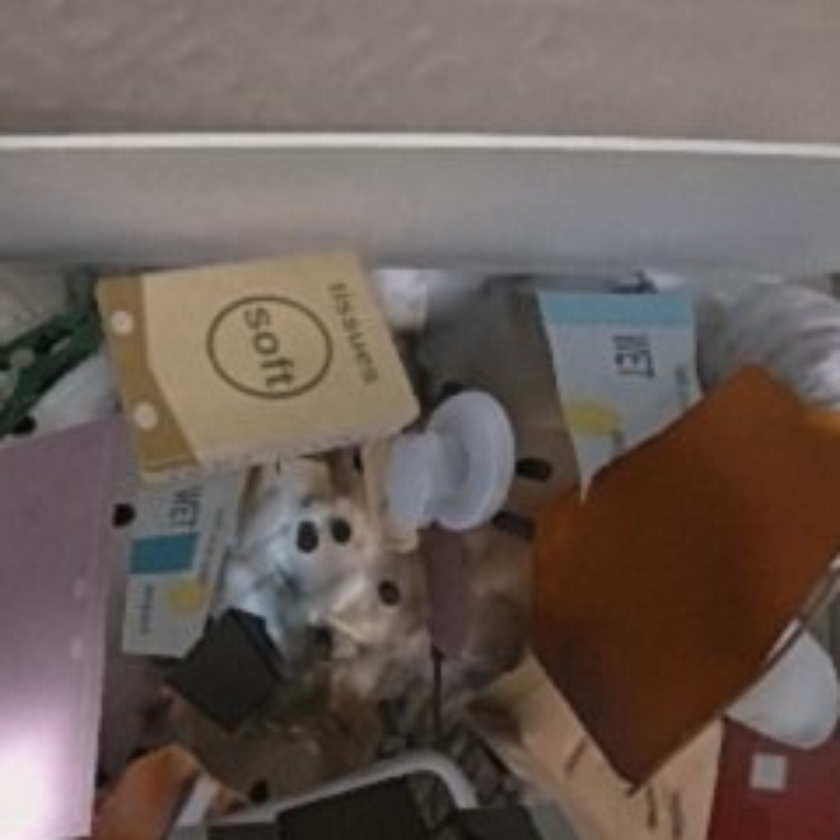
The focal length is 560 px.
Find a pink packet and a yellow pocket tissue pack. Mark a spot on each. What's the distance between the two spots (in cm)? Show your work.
Pink packet: pixel (1, 764), depth ≈ 14.7 cm
Yellow pocket tissue pack: pixel (334, 383), depth ≈ 15.1 cm
Difference in the image plane ≈ 13.2 cm
Depth difference = 15.1 − 14.7 = 0.4 cm
Total distance = √(difference in the image plane² + depth difference²) = √(13.2² + 0.4²) = 13.2 cm
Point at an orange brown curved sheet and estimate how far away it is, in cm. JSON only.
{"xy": [666, 638], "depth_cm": 14.5}
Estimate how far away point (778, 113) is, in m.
0.238
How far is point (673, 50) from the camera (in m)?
0.235
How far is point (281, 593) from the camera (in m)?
0.191
